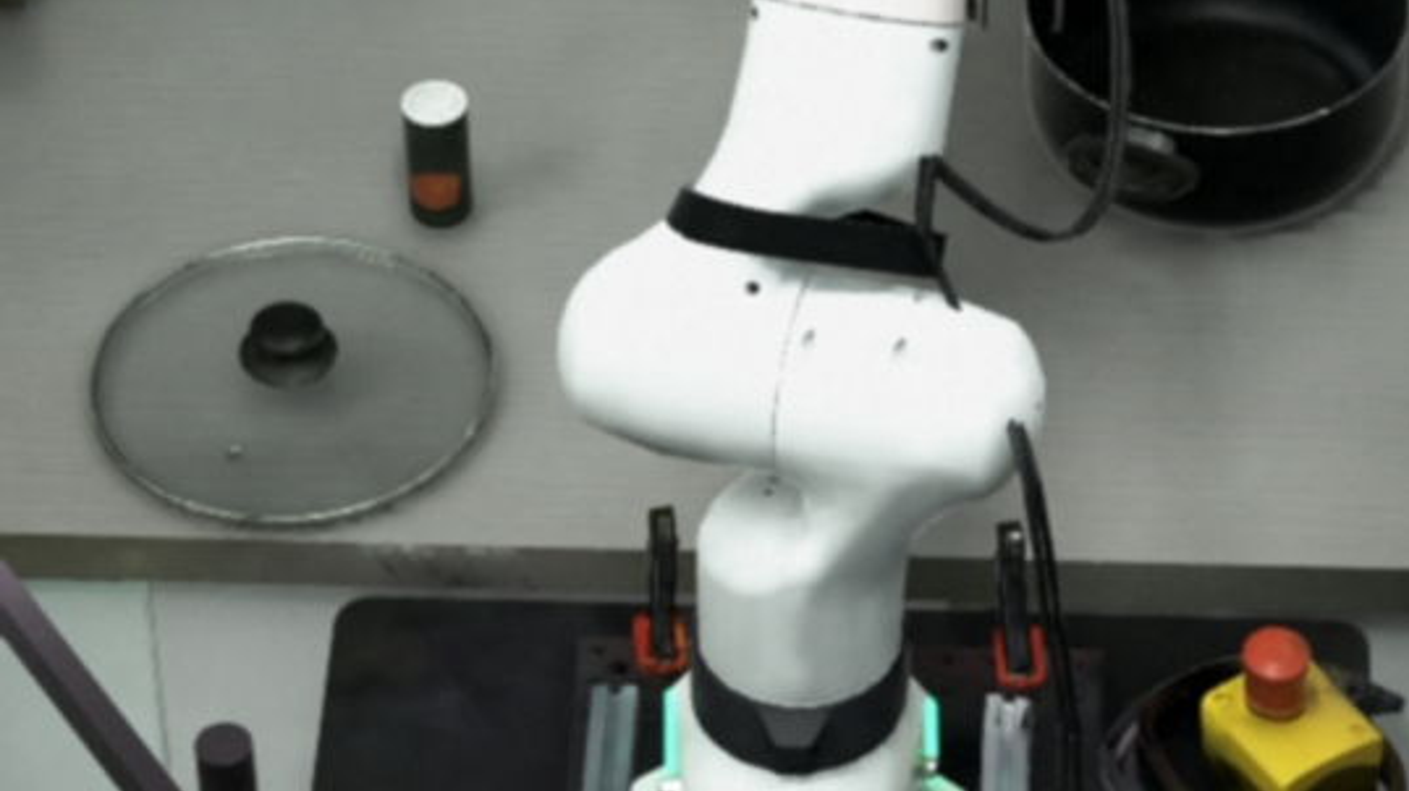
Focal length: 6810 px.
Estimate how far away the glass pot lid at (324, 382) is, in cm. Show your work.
Physical span ≈ 24.4 cm
Edges: (89, 382), (494, 382)
Span in pixels = 494 - 89 = 405 px
Depth = focal length × physical span / span in pixels = 6810 × 24.4 / 405 = 410.3 cm
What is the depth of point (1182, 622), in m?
3.929
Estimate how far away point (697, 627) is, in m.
3.675
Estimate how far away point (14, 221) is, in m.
4.222
